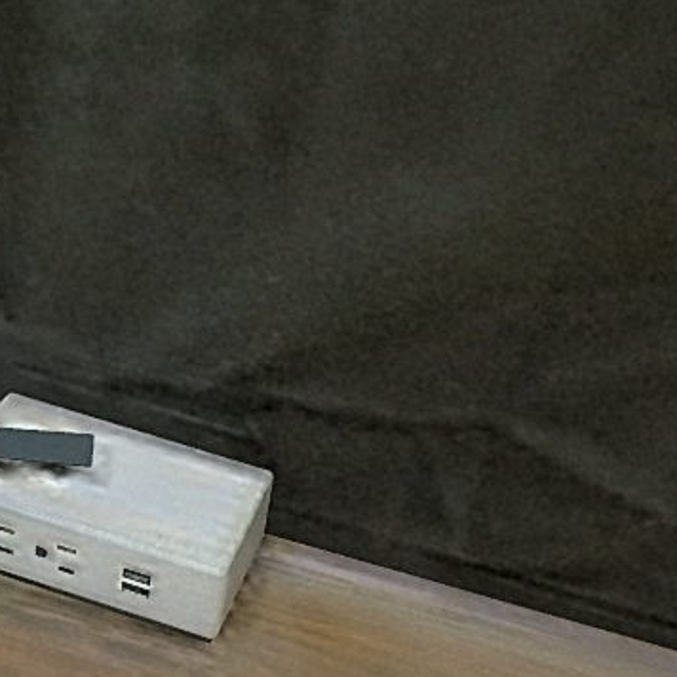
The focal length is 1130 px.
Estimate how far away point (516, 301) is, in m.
0.49
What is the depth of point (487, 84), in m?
0.44
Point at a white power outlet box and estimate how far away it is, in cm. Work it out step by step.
Pixel: (168, 535)
Opposite edges: (69, 596), (125, 428)
Size in the image = √((125 - 69)² + (596 - 428)²) = 177 px
Physical size ≈ 8.2 cm
Distance = focal length × physical size / size in the image = 1130 × 8.2 / 177 = 52.4 cm
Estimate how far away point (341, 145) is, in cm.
47.6
